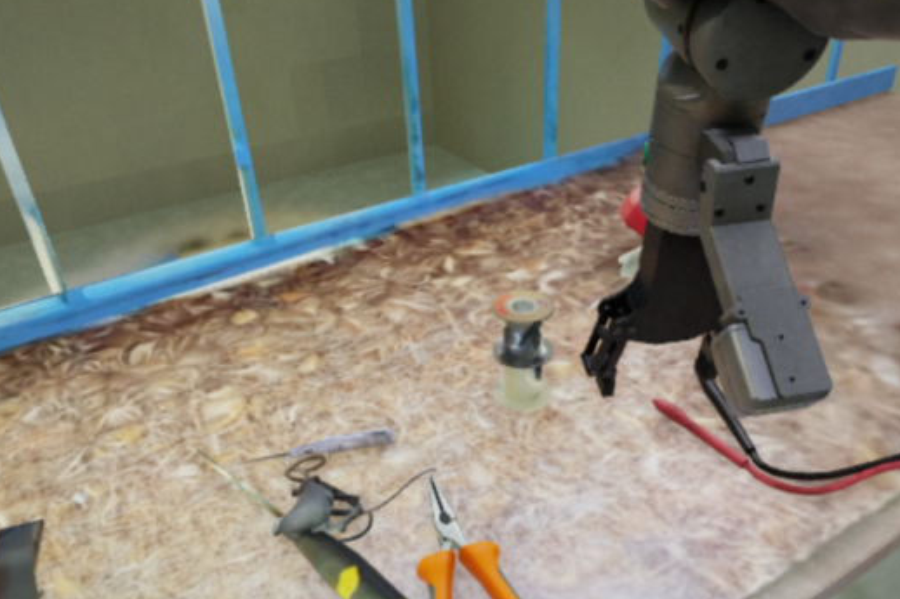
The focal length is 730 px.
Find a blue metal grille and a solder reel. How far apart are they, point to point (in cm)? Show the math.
Blue metal grille: at (402, 216), depth ≈ 92.3 cm
Solder reel: at (515, 311), depth ≈ 59.5 cm
Difference in the image plane ≈ 17.0 cm
Depth difference = 92.3 - 59.5 = 32.8 cm
Distance = √(difference in the image plane² + depth difference²) = √(17.0² + 32.8²) = 36.9 cm
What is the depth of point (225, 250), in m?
0.818
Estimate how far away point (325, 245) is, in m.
0.882
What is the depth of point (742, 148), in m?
0.342
